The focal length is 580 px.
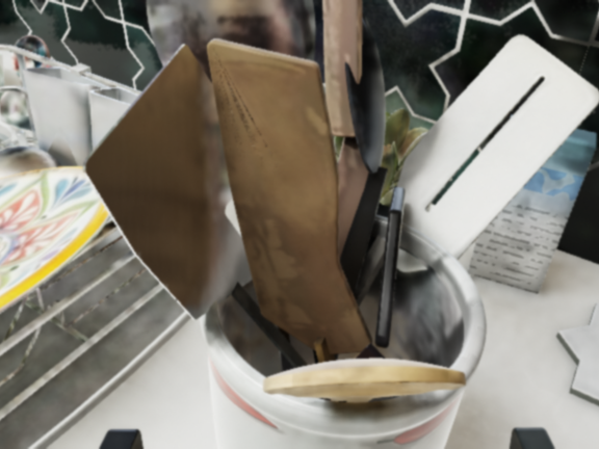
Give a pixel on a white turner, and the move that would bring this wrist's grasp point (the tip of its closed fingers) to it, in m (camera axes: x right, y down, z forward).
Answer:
(434,155), offset (0.073, -0.092, 0.188)

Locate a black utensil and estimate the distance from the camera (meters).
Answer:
[365,117], 0.299 meters

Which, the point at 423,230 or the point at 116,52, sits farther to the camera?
the point at 116,52

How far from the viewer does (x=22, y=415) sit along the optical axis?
1.383 ft

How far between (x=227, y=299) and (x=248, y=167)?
0.092 meters

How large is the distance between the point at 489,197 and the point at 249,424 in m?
0.175

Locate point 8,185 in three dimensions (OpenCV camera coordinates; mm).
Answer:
(-244, -33, 496)

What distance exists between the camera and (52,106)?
1.793 ft

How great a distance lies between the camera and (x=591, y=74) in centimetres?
47.3

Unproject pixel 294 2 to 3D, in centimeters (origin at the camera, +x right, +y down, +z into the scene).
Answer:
(-0.2, -11.2, 29.2)

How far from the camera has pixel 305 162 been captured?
0.240m

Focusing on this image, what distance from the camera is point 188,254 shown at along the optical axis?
9.56 inches

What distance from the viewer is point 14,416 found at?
1.381 ft

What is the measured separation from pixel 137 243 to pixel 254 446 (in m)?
0.124

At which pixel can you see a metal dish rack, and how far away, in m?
[82,348], 0.431 m

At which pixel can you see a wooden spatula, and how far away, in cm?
[279, 196], 25.3 cm

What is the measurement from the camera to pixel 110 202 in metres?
0.185

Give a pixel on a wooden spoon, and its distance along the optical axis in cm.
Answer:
[393, 373], 14.4 cm

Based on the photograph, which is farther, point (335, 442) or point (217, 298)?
point (217, 298)

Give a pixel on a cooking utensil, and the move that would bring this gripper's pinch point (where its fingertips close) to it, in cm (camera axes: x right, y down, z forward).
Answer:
(176, 137), offset (-5.3, -8.4, 6.8)

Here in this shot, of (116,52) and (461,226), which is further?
(116,52)

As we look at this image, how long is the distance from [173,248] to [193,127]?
0.049m

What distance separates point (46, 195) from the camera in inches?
18.35
